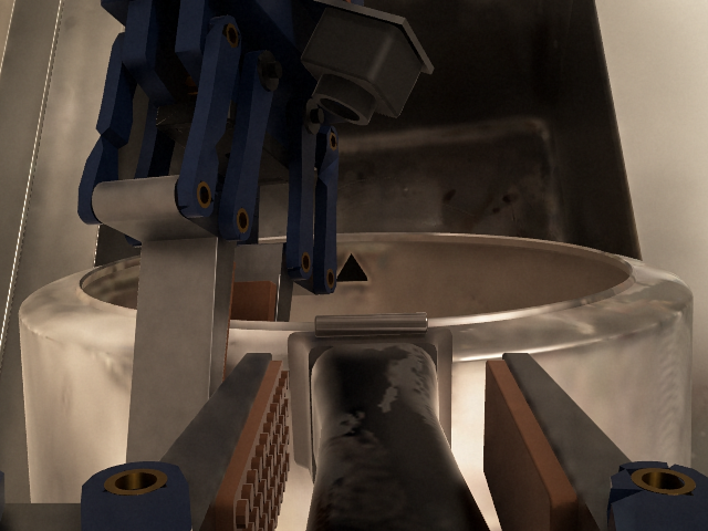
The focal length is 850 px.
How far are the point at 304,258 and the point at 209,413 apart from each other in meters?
0.132

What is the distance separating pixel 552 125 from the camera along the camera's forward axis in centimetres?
96.2

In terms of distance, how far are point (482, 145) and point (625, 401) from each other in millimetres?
779

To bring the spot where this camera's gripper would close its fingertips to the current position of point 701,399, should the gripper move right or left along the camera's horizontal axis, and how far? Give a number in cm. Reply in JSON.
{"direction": "right", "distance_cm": 21.6}

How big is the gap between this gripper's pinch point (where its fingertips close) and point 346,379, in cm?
2.8

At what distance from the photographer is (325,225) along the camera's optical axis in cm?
25.9

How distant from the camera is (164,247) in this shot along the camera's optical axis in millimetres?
212

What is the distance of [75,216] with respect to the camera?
669mm

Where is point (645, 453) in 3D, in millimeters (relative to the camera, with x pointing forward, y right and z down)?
(241, 83, 53)

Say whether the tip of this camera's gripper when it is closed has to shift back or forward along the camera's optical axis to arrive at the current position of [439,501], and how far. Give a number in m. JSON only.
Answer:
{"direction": "back", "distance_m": 0.024}

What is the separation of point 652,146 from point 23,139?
487 millimetres

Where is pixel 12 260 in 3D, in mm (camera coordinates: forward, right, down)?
(658, -261, -4)

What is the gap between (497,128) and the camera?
99.1 cm

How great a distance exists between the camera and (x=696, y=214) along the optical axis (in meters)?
0.591

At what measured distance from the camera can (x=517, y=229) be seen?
93.7 cm

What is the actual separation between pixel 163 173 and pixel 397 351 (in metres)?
0.085

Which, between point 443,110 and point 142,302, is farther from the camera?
point 443,110

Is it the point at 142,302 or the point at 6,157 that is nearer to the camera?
the point at 142,302

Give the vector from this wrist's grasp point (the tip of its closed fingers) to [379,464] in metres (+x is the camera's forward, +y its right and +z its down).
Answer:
(-0.010, -0.002, 0.006)

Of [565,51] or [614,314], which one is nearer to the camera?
[614,314]

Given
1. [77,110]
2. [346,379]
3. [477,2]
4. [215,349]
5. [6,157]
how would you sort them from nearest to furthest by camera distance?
[346,379] < [215,349] < [6,157] < [77,110] < [477,2]

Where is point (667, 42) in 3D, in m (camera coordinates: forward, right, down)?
(0.653, 0.242, -0.172)

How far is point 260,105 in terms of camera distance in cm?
22.1

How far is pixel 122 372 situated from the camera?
0.223 meters

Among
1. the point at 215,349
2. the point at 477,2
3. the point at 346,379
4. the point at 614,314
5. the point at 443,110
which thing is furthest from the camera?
the point at 443,110

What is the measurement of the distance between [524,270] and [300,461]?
0.227 m

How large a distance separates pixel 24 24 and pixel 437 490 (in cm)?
68.5
